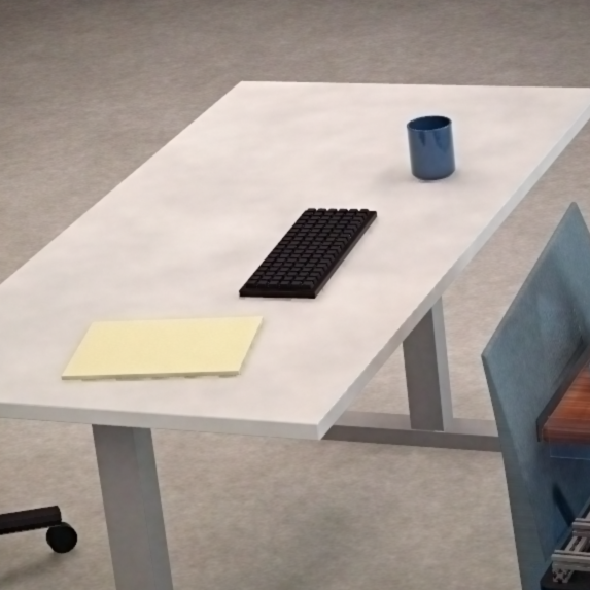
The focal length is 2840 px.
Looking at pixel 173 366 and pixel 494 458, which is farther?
pixel 494 458

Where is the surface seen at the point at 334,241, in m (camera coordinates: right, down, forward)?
(0.065, -0.089, 4.754)

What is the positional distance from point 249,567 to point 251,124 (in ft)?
2.770

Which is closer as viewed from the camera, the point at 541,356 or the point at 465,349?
the point at 541,356

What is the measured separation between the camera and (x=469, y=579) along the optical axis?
5163 millimetres

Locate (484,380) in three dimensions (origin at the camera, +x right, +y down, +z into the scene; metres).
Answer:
(0.397, 0.179, 5.968)

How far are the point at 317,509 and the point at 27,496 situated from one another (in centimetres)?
61.0

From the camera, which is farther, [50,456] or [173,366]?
[50,456]

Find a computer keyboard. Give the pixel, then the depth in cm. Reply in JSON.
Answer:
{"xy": [311, 270], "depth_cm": 464.4}

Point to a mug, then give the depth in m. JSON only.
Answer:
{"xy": [423, 147], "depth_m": 5.000}

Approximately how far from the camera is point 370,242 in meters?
4.781

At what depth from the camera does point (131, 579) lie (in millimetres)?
4457

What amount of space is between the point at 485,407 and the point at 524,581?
1.634 meters

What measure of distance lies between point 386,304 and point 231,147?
0.880m

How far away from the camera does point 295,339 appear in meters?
4.431

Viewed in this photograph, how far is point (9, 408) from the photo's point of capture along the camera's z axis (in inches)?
170.32

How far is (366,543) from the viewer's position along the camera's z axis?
5339 mm

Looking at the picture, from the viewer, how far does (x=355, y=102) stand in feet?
17.970

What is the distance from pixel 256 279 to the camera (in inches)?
182.17
